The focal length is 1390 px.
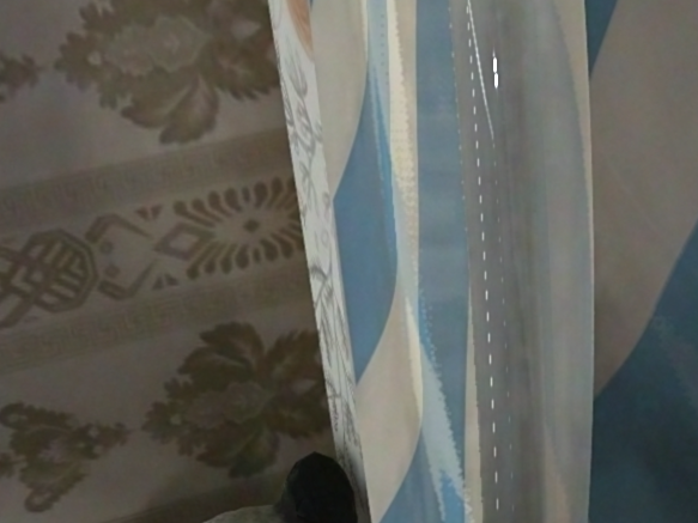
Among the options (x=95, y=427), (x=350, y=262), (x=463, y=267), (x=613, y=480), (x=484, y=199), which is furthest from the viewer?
(x=95, y=427)

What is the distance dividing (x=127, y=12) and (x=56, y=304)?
0.104 metres

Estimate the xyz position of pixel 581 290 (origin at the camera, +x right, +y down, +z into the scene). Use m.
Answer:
(0.013, 0.002, 0.079)

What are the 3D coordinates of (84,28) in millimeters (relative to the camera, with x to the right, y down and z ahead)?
(-81, -72, 435)

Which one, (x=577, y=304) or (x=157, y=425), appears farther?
(x=157, y=425)

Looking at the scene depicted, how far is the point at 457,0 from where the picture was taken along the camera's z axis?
0.209ft

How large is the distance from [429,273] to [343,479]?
295 mm

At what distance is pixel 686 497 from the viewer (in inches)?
7.37

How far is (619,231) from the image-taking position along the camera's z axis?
190mm

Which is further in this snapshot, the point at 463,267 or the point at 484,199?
the point at 463,267

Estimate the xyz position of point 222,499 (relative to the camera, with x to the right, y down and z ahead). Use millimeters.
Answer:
(-48, 91, 537)

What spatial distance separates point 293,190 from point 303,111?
0.090m

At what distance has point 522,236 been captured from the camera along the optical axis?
0.066 meters

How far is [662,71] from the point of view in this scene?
16.5 centimetres

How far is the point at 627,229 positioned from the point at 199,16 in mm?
280

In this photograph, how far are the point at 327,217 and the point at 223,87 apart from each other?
0.080m

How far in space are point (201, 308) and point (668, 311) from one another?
32.7 cm

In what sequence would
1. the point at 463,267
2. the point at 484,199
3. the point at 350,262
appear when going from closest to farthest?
the point at 484,199 < the point at 463,267 < the point at 350,262

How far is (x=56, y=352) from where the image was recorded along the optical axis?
1.593ft

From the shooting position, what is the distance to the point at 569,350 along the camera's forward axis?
0.076m

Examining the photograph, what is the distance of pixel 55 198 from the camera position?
459 mm

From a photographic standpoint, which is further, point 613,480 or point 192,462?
point 192,462

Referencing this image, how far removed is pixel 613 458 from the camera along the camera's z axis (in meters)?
0.204
